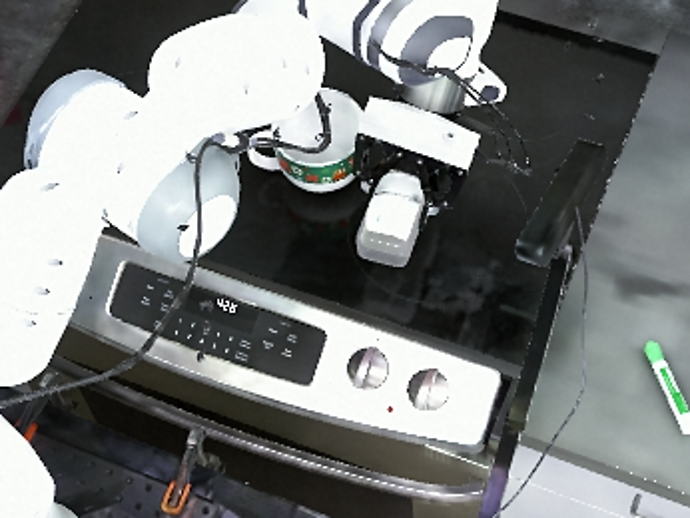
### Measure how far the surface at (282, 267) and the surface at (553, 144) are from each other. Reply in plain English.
I get 1.3 ft.

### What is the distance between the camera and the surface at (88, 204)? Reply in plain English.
The surface at (88, 204) sits about 4.4 ft away.

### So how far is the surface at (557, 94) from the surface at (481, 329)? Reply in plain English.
I'd say 1.2 ft.

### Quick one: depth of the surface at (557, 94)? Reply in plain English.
6.6 ft.

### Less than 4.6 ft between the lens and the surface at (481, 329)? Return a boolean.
False

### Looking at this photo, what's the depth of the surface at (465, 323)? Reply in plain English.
Maybe 6.1 ft.

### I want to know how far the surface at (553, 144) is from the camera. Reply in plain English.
Estimated at 6.5 ft.

